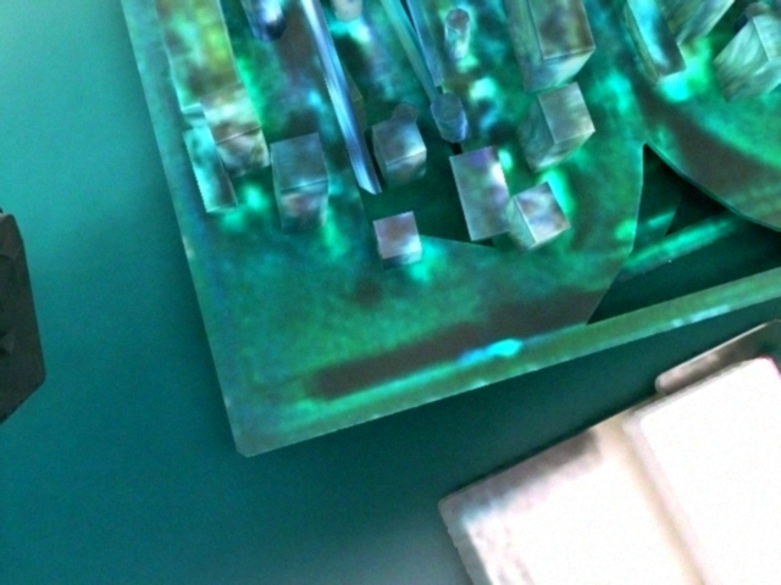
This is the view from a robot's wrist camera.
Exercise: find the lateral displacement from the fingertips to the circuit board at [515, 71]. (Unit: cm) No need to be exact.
2 cm right

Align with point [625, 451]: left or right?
right

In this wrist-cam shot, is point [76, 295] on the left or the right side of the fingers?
left

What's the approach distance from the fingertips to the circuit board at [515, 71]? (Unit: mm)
68 mm

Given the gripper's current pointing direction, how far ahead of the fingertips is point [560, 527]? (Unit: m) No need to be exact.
0.04 m

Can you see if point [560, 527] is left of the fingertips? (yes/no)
no

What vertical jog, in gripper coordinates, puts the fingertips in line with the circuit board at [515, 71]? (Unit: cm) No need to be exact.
2 cm up

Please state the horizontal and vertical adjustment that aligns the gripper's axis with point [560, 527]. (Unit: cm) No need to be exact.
3 cm right, 6 cm down

